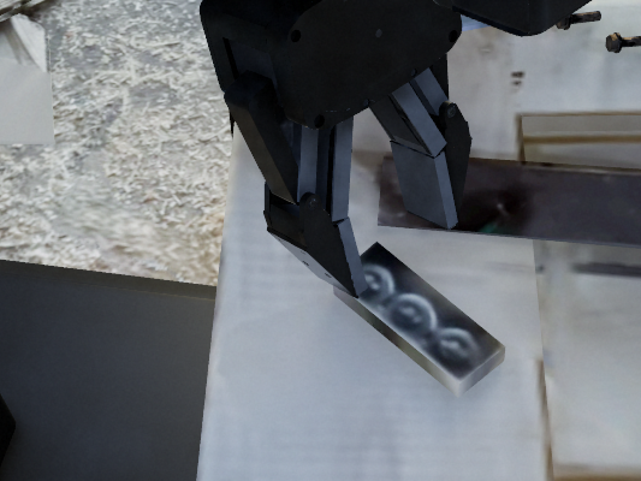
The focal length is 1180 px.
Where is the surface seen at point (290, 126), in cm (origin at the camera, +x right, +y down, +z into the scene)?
(-1.1, -4.2, 44.1)

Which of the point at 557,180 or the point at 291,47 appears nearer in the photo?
the point at 291,47

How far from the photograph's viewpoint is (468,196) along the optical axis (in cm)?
55.7

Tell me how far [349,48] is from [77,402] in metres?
0.93

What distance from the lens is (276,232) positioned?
46.9cm

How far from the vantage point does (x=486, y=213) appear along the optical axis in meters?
0.55

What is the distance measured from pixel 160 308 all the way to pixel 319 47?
956 millimetres

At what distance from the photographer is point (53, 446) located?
4.056 ft

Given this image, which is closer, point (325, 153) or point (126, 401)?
point (325, 153)

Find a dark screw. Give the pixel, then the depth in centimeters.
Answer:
(612, 46), 60.5 centimeters

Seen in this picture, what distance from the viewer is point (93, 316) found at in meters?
1.33

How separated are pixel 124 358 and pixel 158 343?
0.04 m

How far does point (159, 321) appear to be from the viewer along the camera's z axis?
52.15 inches

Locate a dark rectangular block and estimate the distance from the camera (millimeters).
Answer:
(422, 330), 501 millimeters

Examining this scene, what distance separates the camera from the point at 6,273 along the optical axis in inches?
54.36

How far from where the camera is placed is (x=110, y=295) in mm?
1352

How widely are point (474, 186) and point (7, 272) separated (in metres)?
0.93

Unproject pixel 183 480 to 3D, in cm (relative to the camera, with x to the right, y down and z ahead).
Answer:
(-13.9, 24.4, 120.2)

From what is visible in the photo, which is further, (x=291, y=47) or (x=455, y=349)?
(x=455, y=349)
